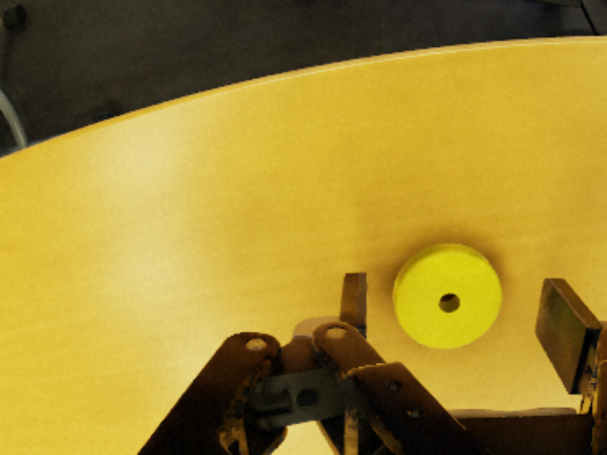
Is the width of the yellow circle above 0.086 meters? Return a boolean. false
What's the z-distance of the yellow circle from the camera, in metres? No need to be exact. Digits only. 0.17
